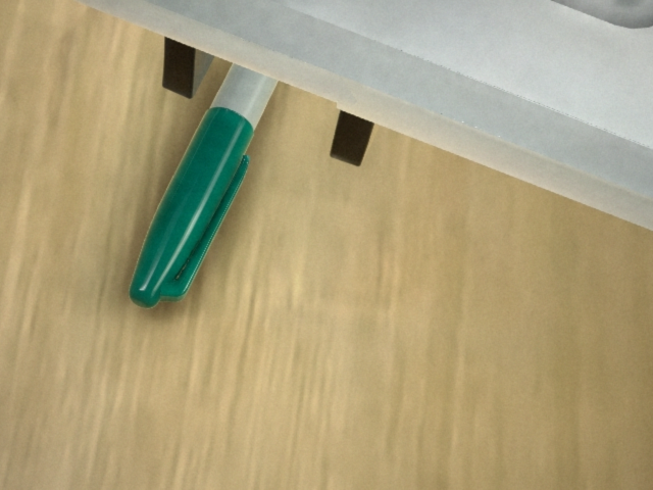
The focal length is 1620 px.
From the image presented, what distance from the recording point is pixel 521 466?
365mm

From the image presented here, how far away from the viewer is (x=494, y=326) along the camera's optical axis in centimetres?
37.8

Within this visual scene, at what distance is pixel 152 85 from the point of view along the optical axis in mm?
395

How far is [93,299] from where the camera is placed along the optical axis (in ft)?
1.216

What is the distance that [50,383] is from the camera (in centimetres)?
36.1

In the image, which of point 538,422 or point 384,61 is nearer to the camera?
point 384,61

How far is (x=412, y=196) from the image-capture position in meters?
0.390

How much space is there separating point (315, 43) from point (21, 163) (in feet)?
0.779

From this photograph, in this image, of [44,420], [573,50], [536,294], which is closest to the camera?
[573,50]

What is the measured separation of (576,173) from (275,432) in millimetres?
212

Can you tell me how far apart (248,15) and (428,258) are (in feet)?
0.756

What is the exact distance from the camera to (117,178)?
1.259 ft

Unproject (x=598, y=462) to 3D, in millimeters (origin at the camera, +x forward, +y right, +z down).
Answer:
(367, 61, 49)

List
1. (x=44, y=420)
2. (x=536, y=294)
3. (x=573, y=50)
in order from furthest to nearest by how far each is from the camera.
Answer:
(x=536, y=294) → (x=44, y=420) → (x=573, y=50)

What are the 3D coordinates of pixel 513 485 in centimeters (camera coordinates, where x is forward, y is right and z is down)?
(36.2, 4.2, 5.4)

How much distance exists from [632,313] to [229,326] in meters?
0.095

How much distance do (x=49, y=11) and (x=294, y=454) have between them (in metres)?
0.128

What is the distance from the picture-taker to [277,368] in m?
0.368

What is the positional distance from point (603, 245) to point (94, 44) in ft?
0.438

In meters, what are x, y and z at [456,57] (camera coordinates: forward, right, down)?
(0.154, 0.012, -0.018)

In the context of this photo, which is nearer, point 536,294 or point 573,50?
point 573,50

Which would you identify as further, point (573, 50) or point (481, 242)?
point (481, 242)

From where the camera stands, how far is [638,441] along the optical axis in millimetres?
370
